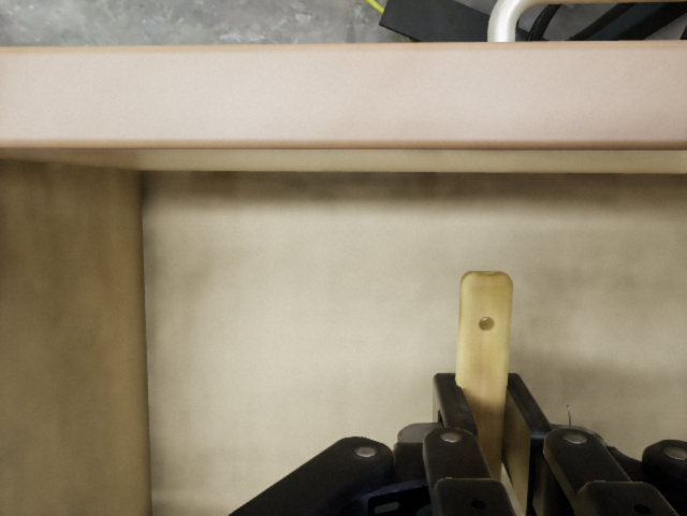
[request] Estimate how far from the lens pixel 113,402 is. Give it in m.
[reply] Around 0.208m.
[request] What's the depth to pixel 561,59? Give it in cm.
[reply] It's about 9.5cm away.
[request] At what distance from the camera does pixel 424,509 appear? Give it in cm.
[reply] Maybe 11.6cm.
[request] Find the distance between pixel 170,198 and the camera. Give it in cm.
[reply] Around 22.8cm.
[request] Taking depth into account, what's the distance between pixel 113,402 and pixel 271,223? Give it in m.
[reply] It's about 0.088m.
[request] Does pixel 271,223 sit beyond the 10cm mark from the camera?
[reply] yes
